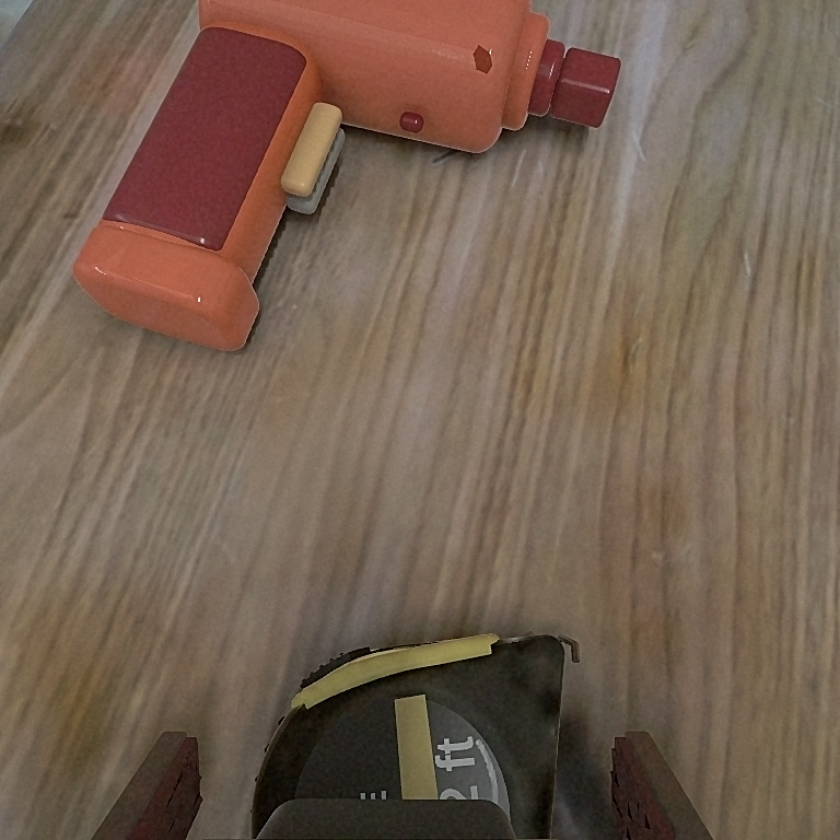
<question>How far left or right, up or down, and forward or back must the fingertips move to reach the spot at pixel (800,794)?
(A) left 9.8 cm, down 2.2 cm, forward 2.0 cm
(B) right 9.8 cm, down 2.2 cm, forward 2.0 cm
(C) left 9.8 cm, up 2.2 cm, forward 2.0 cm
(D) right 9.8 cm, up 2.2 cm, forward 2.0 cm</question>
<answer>(B)</answer>
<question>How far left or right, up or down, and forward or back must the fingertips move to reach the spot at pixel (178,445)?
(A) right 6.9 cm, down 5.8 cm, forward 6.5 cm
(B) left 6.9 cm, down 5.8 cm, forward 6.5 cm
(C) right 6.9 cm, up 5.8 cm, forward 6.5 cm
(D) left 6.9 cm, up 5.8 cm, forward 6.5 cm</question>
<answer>(D)</answer>
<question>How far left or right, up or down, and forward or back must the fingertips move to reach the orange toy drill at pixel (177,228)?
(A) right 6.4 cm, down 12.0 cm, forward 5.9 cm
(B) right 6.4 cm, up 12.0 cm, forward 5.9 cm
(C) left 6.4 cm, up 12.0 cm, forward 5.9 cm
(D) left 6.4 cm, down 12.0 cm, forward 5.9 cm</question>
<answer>(C)</answer>
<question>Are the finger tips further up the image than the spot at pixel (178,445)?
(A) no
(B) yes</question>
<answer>(A)</answer>
